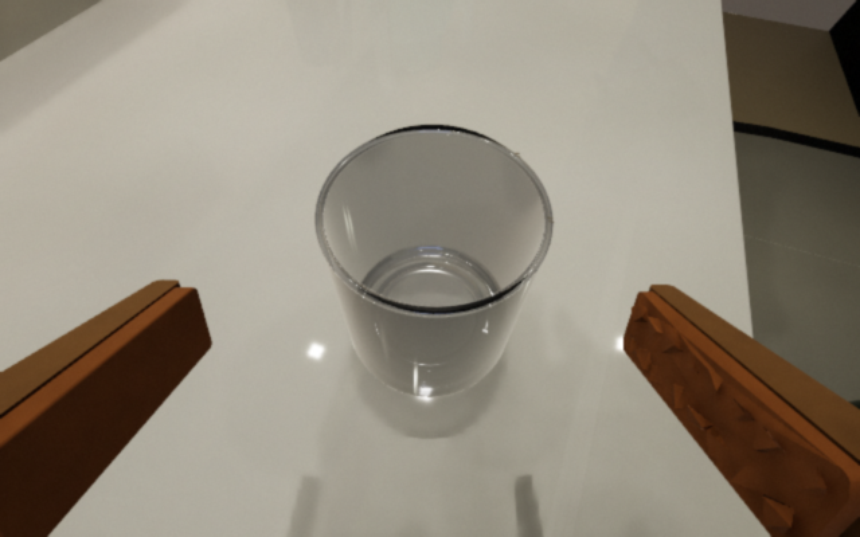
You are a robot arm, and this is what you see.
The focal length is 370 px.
Could you work out how far sideways the hand needs to shift to line up with the spot at pixel 269,102, in inches? Round it.

left 4

Would you say the spot at pixel 152,165 is left or right of the gripper?

left

which direction should the robot hand go, and how much, to face the spot at pixel 672,61 straight on
Give it in inches. Round it.

right 8, up 3

